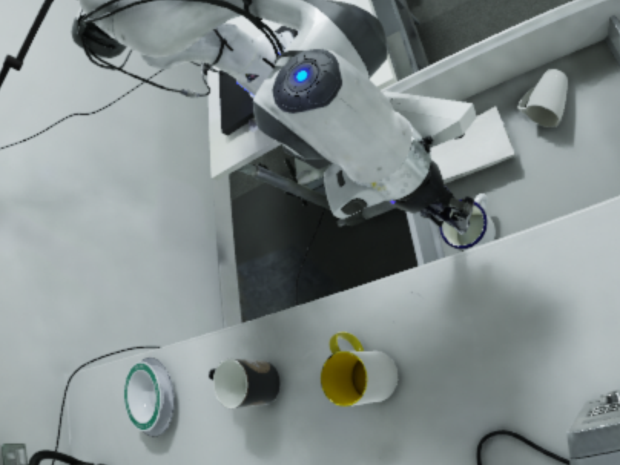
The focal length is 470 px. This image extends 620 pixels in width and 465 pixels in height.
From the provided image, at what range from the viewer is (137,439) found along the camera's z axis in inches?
42.72

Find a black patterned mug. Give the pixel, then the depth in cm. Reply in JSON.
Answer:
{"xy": [227, 375], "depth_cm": 84.8}

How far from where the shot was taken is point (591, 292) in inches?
21.81

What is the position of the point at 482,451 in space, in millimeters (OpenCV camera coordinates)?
(247, 314, 593)

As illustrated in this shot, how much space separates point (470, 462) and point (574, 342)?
0.752 ft

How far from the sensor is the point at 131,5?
489mm

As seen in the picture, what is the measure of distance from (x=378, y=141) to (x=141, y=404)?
36.94 inches

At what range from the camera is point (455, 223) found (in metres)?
0.60

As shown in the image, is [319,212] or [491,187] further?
[319,212]

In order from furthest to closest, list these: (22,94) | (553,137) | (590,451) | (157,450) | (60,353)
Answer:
(22,94) > (60,353) > (157,450) > (553,137) > (590,451)

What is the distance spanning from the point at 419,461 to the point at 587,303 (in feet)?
1.12

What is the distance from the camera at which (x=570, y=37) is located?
774 mm

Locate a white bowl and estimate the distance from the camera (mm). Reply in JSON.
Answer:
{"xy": [148, 385], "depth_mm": 1074}

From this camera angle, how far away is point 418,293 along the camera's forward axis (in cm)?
71.7

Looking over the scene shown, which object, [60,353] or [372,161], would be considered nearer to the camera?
[372,161]

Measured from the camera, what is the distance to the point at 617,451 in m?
0.29

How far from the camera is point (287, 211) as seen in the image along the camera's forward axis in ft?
7.08

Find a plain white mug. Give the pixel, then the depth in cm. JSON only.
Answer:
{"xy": [548, 98], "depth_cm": 76.6}

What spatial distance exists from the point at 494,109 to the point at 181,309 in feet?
4.97

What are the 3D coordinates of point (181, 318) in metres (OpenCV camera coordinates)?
(-0.541, 0.359, 1.910)
